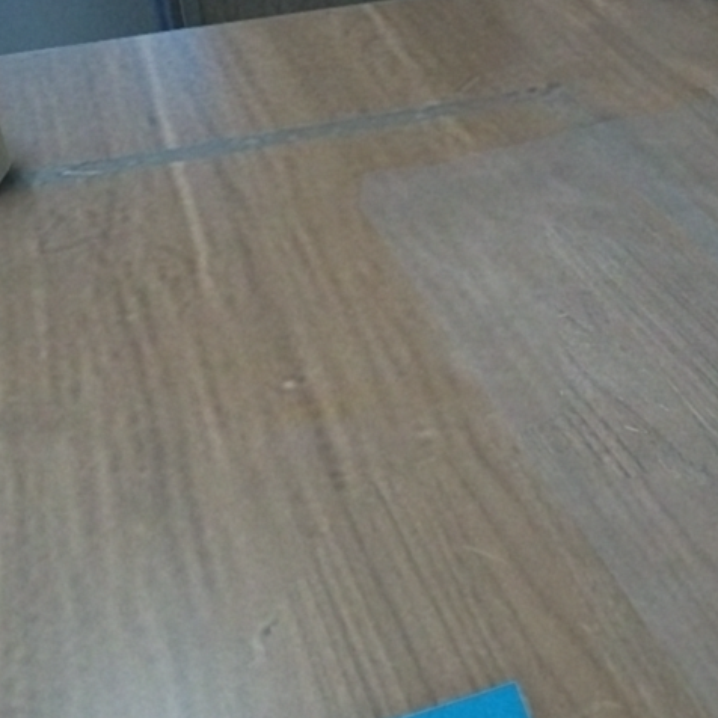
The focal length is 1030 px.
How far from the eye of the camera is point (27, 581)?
36.3cm

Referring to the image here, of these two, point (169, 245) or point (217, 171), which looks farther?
point (217, 171)

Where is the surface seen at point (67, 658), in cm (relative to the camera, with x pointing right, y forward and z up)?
(-9.3, 33.4, -9.6)

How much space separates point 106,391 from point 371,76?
0.35 meters

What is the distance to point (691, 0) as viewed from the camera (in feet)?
2.58

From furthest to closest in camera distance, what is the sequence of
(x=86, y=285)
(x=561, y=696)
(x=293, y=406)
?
(x=86, y=285) → (x=293, y=406) → (x=561, y=696)

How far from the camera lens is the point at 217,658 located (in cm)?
32.8

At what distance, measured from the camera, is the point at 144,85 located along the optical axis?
0.72m

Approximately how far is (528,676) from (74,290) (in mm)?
309

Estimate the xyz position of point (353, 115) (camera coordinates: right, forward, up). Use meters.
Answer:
(-0.003, 0.660, 0.153)

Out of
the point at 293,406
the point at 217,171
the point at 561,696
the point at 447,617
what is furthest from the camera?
the point at 217,171

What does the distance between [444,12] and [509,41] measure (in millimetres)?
81

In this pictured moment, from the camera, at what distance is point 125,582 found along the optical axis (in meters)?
0.36

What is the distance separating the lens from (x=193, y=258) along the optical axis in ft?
1.75

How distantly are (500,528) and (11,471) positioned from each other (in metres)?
0.19

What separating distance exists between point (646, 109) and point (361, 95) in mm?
184

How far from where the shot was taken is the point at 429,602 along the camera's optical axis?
1.107ft

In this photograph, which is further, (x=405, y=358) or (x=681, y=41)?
(x=681, y=41)

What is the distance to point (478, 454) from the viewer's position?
0.39 m

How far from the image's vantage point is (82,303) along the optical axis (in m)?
0.51

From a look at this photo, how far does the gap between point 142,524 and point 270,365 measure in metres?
0.10

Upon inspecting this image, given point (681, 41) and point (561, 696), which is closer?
point (561, 696)

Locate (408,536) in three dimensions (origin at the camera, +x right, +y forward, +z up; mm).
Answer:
(17, 363, -63)
